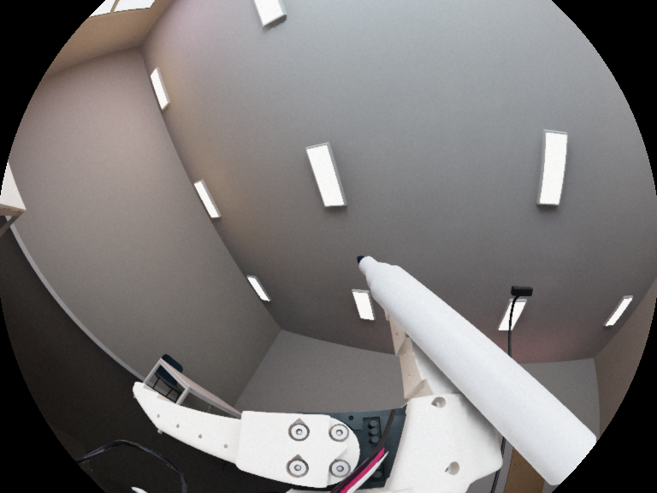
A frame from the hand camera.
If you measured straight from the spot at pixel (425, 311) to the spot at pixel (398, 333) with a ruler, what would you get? 2.7 centimeters
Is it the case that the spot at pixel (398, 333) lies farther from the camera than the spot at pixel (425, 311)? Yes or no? Yes
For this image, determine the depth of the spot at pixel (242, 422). 4.6 centimeters
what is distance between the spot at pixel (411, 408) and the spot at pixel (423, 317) 2.9 centimeters
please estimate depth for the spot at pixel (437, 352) 5.9 centimeters
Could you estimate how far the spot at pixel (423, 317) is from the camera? 6.8 centimeters
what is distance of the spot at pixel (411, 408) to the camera 4.9 centimeters
